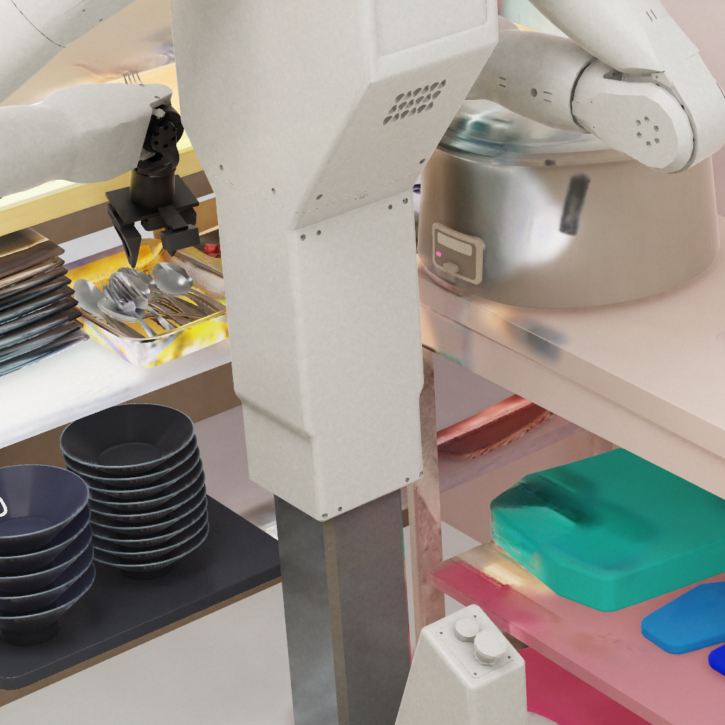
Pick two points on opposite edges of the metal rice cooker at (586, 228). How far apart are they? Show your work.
Real size ≈ 39.7 cm
Edges: (419, 216), (719, 238)
Apparent size = √((719 - 419)² + (238 - 216)²) = 301 px
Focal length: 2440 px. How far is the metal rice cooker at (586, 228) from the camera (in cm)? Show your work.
Distance = focal length × real size / apparent size = 2440 × 39.7 / 301 = 321.8 cm
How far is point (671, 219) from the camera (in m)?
3.133
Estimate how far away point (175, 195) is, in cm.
313.7
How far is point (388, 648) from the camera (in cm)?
312.5
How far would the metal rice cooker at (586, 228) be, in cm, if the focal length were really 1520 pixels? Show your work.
Distance = focal length × real size / apparent size = 1520 × 39.7 / 301 = 200.5 cm
